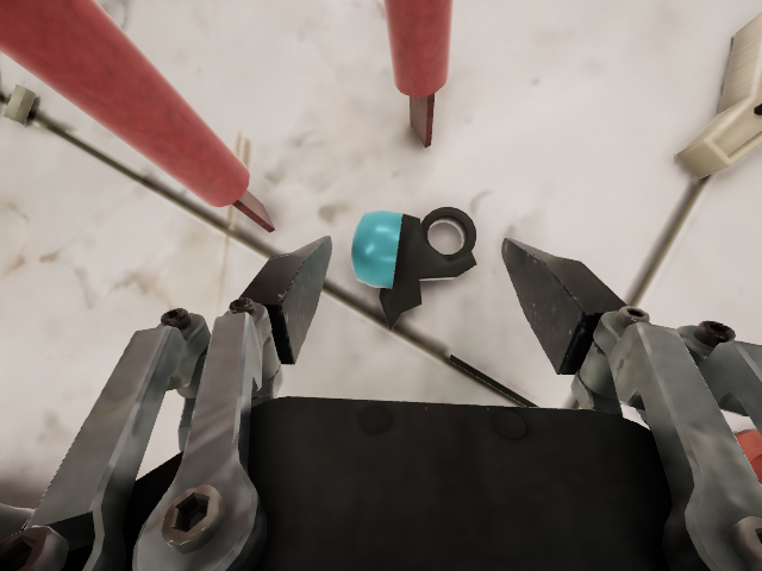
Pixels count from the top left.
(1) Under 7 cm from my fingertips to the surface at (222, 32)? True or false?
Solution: false
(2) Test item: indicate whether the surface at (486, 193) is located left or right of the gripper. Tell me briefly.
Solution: Right.
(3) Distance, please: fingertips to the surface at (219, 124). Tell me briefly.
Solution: 11.6 cm.
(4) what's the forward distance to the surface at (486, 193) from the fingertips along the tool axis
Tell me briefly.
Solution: Still 2.9 cm.
